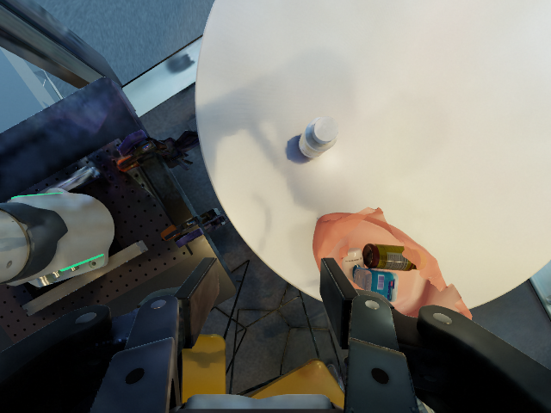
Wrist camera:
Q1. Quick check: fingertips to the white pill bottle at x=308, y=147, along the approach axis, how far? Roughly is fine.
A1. 26 cm

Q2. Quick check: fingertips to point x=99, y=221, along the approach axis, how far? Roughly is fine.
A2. 28 cm

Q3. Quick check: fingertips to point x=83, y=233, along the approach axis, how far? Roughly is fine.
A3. 25 cm

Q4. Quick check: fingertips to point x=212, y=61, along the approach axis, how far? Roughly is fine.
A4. 32 cm

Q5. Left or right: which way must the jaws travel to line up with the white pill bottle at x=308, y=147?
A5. right

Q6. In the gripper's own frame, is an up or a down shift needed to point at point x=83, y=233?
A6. down

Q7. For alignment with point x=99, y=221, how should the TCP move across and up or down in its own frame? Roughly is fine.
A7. 34 cm to the left; 4 cm down

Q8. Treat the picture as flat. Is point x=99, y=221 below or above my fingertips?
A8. above

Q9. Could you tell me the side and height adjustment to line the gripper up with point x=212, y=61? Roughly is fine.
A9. 12 cm to the left; 27 cm up

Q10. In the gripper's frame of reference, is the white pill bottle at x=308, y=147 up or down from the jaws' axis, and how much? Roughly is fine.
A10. 10 cm up

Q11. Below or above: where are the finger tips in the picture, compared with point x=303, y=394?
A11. above

